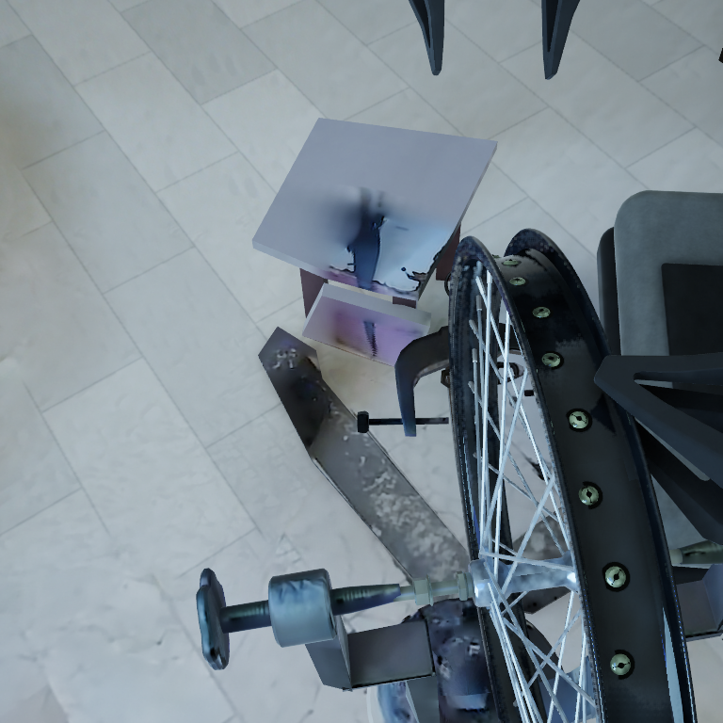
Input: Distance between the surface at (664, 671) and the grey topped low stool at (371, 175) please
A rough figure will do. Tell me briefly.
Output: Roughly 82 centimeters in a straight line.
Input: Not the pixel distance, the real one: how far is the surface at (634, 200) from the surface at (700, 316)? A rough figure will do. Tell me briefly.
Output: About 19 centimeters apart.
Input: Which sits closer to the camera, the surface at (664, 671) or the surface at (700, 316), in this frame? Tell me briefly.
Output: That's the surface at (664, 671).
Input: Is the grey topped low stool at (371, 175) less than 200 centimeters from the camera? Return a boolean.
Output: true
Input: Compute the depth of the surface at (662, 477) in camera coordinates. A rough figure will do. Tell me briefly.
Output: Maybe 39 centimeters.
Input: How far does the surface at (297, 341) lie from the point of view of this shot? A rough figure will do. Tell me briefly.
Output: 123 centimeters.
